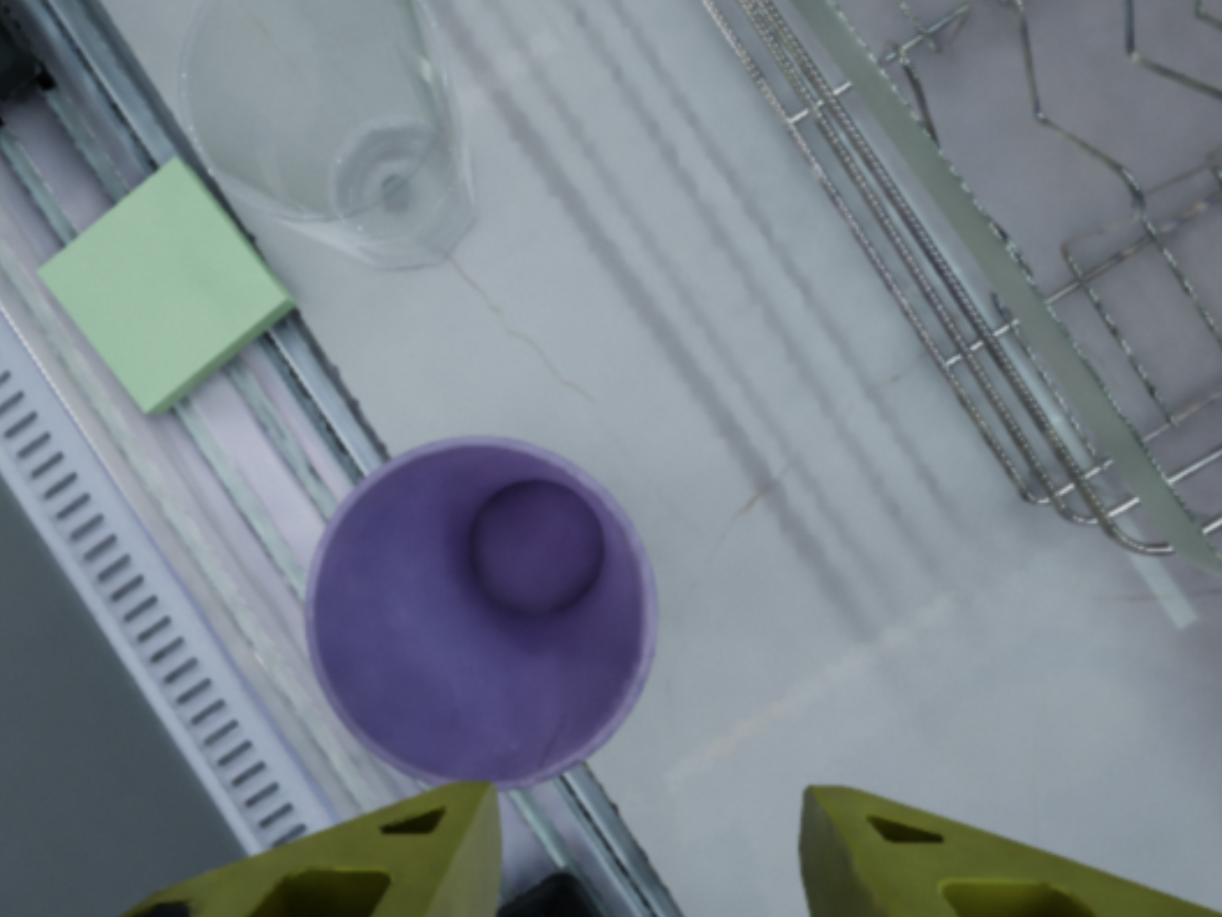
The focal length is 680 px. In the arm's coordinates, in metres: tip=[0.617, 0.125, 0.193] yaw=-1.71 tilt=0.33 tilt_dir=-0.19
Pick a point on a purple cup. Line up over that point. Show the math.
Purple cup: at (470, 612)
Spot straight below the gripper: (627, 609)
Error right in the picture: about -0.060 m
Error up in the picture: about -0.013 m
Picture right, in the arm's axes = (cos(yaw), sin(yaw)) = (cos(-1.71), sin(-1.71)) = (-0.139, -0.990)
Picture up, in the arm's axes = (-sin(yaw), cos(yaw)) = (0.990, -0.139)
Move = error right * picture right + error up * picture up = -0.060 * (-0.139, -0.990) + (-0.013) * (0.990, -0.139) = (-0.005, 0.061) m
Goal = tip + move = (0.617, 0.125) + (-0.005, 0.061) = (0.612, 0.186) m
Length of the move = sqrt((-0.005)^2 + 0.061^2) = 0.061 m
Lined up before moving (within 0.02 m)? 0.061 >= 0.02, so no
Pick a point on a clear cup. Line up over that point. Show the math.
Clear cup: at (369, 59)
Spot straight below the gripper: (627, 609)
Error right in the picture: about -0.087 m
Error up in the picture: about 0.194 m
Picture right, in the arm's axes = (cos(yaw), sin(yaw)) = (cos(-1.71), sin(-1.71)) = (-0.139, -0.990)
Picture up, in the arm's axes = (-sin(yaw), cos(yaw)) = (0.990, -0.139)
Move = error right * picture right + error up * picture up = -0.087 * (-0.139, -0.990) + 0.194 * (0.990, -0.139) = (0.204, 0.059) m
Goal = tip + move = (0.617, 0.125) + (0.204, 0.059) = (0.821, 0.184) m
Length of the move = sqrt(0.204^2 + 0.059^2) = 0.212 m
Lined up before moving (within 0.02 m)? 0.212 >= 0.02, so no
